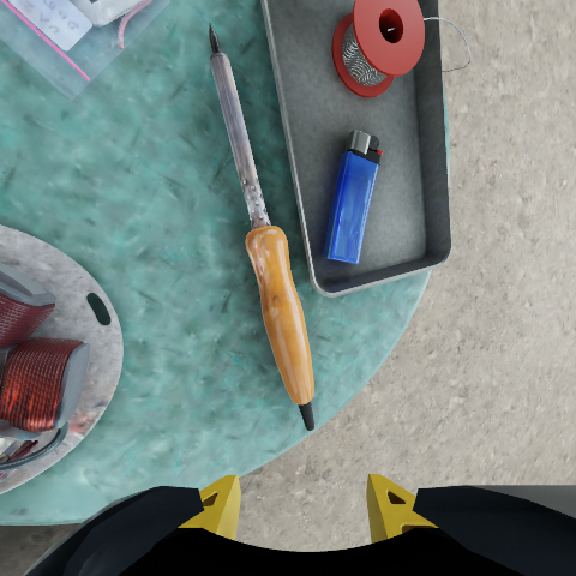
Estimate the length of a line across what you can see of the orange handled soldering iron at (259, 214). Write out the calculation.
Actual size: about 22.9 cm
Endpoints: (216, 33), (311, 430)
Apparent size = sqrt((311 - 216)^2 + (430 - 33)^2) = 408 px
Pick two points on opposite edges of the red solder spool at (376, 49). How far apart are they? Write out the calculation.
Actual size: about 5.2 cm
Endpoints: (331, 49), (423, 49)
Apparent size = 423 - 331 = 92 px
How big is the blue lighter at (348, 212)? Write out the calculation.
Actual size: about 7.9 cm
Endpoints: (338, 260), (366, 134)
Apparent size = sqrt((366 - 338)^2 + (260 - 134)^2) = 129 px
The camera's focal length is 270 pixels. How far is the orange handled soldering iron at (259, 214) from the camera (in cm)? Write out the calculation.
Depth = focal length * actual size / apparent size = 270 * 22.9 / 408 = 15.2 cm
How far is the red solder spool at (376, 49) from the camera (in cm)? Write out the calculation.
Depth = focal length * actual size / apparent size = 270 * 5.2 / 92 = 15.3 cm
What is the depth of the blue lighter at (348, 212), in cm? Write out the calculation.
Depth = focal length * actual size / apparent size = 270 * 7.9 / 129 = 16.5 cm
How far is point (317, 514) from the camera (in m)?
0.81
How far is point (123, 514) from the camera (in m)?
0.01
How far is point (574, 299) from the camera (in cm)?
112.2
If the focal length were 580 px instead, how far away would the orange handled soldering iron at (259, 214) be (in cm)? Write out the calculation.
Depth = focal length * actual size / apparent size = 580 * 22.9 / 408 = 32.6 cm
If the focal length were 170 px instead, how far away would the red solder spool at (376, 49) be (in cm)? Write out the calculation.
Depth = focal length * actual size / apparent size = 170 * 5.2 / 92 = 9.6 cm
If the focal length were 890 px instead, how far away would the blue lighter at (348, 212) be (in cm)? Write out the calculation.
Depth = focal length * actual size / apparent size = 890 * 7.9 / 129 = 54.5 cm
